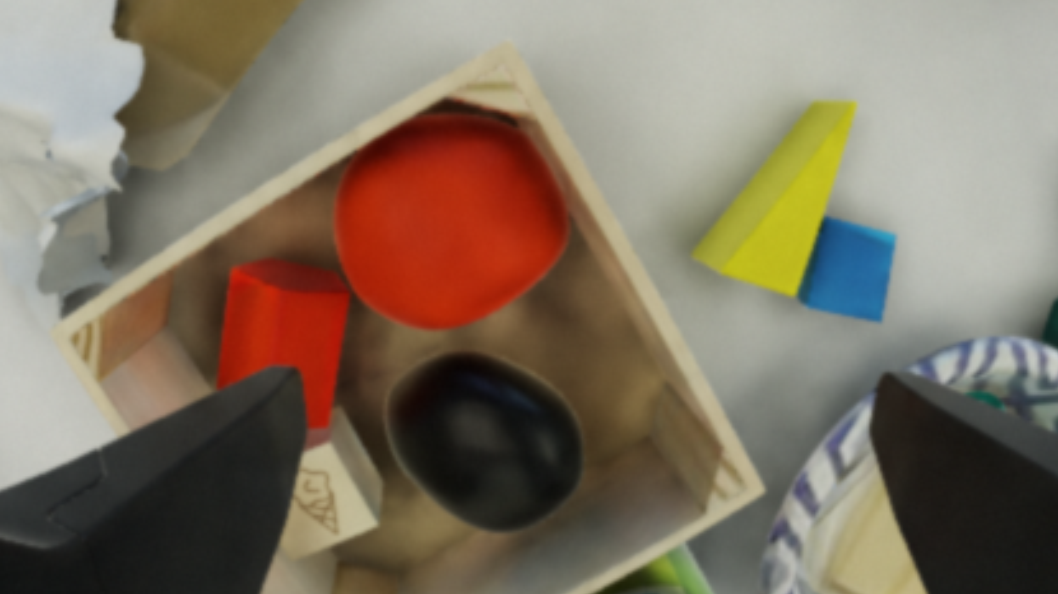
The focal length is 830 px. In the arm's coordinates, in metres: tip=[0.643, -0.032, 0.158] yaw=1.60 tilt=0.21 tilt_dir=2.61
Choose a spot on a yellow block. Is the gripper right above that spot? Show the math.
Yellow block: at (778, 230)
Where the gripper would land: (526, 278)
Error right in the picture ≈ 0.073 m
Error up in the picture ≈ 0.009 m
Picture right, in the arm's axes = (cos(yaw), sin(yaw)) = (cos(1.60), sin(1.60)) = (-0.029, 1.000)
Picture up, in the arm's axes = (-sin(yaw), cos(yaw)) = (-1.000, -0.029)
Move = error right * picture right + error up * picture up = 0.073 * (-0.029, 1.000) + 0.009 * (-1.000, -0.029) = (-0.011, 0.073) m
New position = tip + move = (0.643, -0.032) + (-0.011, 0.073) = (0.632, 0.041) m
Length of the move = sqrt((-0.011)^2 + 0.073^2) = 0.074 m
Lined up (within 0.02 m)? 0.074 >= 0.02, so no
